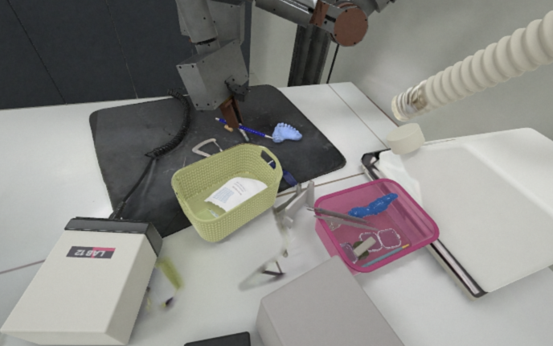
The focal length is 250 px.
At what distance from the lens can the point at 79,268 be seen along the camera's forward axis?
0.301m

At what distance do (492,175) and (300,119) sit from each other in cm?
45.9

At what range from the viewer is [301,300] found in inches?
10.91

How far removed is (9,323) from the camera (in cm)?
25.9

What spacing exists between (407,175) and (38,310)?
0.569 metres

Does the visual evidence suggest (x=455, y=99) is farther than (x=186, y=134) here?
No

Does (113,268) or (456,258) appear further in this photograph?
(456,258)

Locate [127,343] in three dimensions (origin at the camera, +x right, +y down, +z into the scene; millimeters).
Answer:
(-185, 211, 314)

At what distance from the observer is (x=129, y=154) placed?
21.16 inches

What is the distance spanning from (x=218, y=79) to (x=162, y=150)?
0.653 ft

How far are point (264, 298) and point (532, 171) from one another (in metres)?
0.408

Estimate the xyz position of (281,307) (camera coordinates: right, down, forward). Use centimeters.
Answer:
(0.6, 14.6, 27.0)

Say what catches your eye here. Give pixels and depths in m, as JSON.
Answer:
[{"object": "green plastic basket", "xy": [215, 224], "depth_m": 0.374}, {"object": "black handpiece cable", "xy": [186, 115], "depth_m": 0.625}, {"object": "blue dental cast", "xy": [284, 132], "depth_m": 0.640}]

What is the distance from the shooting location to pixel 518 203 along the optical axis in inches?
12.75

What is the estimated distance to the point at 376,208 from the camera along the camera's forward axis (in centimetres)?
49.1

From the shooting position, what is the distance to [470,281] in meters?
0.401

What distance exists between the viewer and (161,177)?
0.506 m

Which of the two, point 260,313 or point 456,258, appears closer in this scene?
point 260,313
